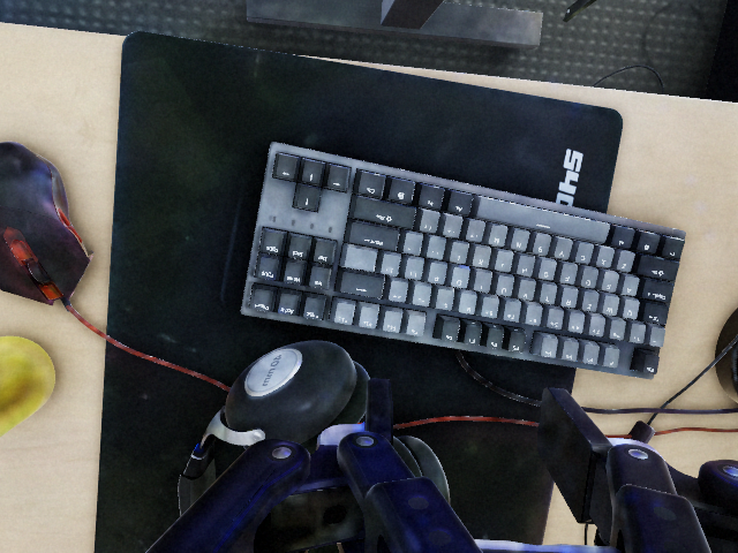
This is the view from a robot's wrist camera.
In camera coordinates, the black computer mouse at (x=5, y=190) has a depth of 36 cm.
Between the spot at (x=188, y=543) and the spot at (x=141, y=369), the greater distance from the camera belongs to the spot at (x=141, y=369).
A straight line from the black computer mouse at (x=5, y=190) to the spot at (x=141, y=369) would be 16 cm long.
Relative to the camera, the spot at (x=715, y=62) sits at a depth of 123 cm.
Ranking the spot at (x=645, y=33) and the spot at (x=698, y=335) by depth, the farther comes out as the spot at (x=645, y=33).
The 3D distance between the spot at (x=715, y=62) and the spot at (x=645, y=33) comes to 18 cm.
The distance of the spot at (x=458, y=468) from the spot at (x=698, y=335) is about 26 cm.
